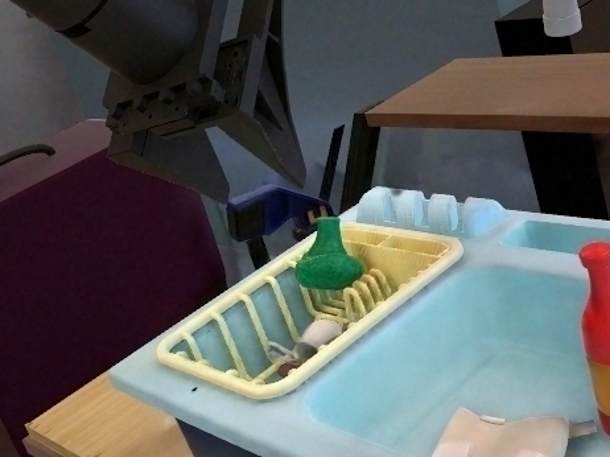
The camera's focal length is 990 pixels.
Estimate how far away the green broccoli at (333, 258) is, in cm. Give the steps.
Real span ≈ 4.2 cm
Endpoints: (310, 247), (362, 272)
Span in the image = √((362 − 310)² + (272 − 247)²) = 58 px
Distance = focal length × real span / span in the image = 990 × 4.2 / 58 = 71.7 cm
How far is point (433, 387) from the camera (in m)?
0.61
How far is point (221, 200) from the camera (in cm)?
60.7
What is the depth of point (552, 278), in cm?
59.3
